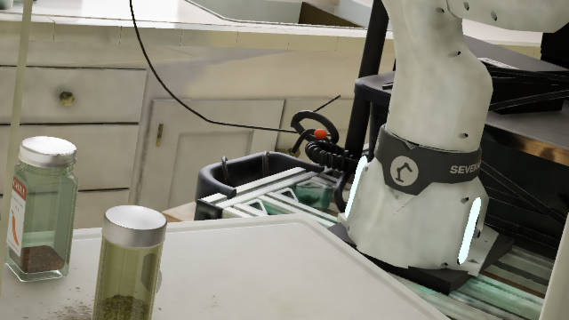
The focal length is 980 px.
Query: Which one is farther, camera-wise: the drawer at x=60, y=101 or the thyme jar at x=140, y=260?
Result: The drawer.
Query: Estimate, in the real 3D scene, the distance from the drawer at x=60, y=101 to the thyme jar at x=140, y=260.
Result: 4.9 feet.
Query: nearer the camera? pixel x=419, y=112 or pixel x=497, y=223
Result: Pixel x=419, y=112.
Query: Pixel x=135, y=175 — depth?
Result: 7.5 feet.
